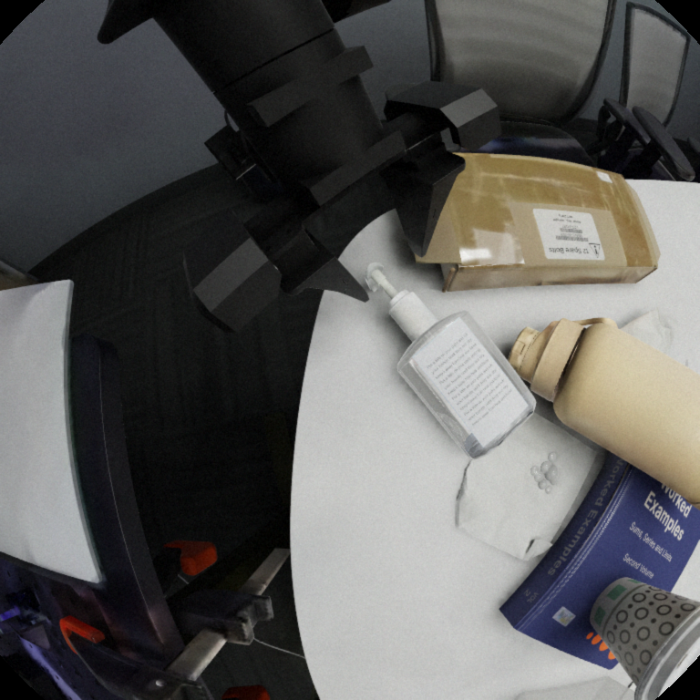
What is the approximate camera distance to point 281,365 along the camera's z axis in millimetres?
1047

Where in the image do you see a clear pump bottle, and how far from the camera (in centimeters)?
[478, 394], 22.0 centimeters

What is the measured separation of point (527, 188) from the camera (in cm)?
24.3

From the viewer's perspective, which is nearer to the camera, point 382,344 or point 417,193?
point 417,193

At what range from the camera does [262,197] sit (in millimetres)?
1138

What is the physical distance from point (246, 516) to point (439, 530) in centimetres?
90.6

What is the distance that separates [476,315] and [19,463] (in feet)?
1.278

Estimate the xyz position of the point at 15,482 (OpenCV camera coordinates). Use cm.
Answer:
(-23.2, 9.2, 12.0)

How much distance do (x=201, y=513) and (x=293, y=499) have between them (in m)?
0.945

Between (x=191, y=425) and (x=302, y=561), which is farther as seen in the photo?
(x=191, y=425)

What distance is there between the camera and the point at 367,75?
36.95 inches

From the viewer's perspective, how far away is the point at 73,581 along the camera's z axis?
0.336ft

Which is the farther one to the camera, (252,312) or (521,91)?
(521,91)

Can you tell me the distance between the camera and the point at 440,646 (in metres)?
0.203

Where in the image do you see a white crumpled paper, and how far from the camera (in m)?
(513, 480), 0.238 m

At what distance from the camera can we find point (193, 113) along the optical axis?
906 millimetres

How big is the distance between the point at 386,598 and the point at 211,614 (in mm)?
153

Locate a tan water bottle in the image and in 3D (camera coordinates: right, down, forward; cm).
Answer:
(625, 390), at (18.6, 2.7, 15.9)

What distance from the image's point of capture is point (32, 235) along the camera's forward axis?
1.028 meters

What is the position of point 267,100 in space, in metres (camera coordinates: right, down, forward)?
(-0.028, -0.083, 0.082)

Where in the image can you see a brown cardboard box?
(508,199)
